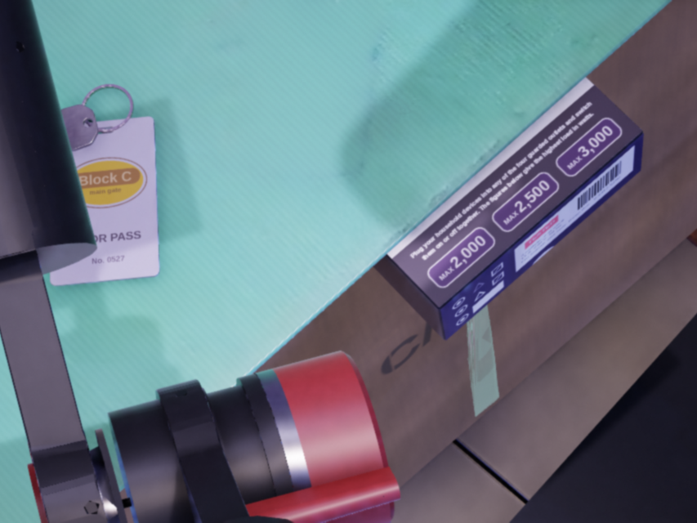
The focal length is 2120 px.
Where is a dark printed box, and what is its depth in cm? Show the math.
Location: (588, 149)
Endpoints: (409, 304), (624, 113)
Apparent size = √((624 − 409)² + (304 − 113)²) = 288 px
Physical size ≈ 14.2 cm
Depth = focal length × physical size ÷ apparent size = 2120 × 14.2 ÷ 288 = 104.5 cm
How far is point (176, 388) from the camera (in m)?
0.713
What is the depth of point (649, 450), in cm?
129.8
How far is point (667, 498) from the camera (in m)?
1.287
